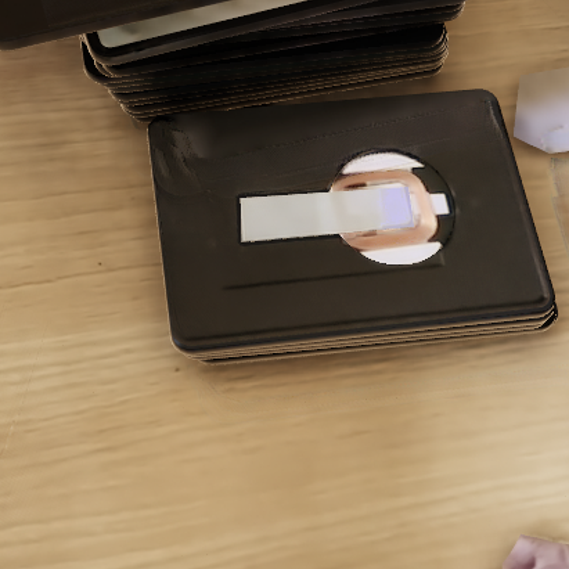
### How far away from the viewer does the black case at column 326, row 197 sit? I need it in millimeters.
Approximately 383 mm.

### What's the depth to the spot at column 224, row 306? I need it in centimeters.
It's about 36.1 cm away.

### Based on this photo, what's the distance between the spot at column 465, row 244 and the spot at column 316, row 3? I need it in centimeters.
approx 11.3 cm

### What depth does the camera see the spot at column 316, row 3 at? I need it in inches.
It's 13.5 in away.

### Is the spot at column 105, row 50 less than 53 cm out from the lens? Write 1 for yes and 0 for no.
1

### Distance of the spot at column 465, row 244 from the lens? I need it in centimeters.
Its depth is about 38.3 cm.

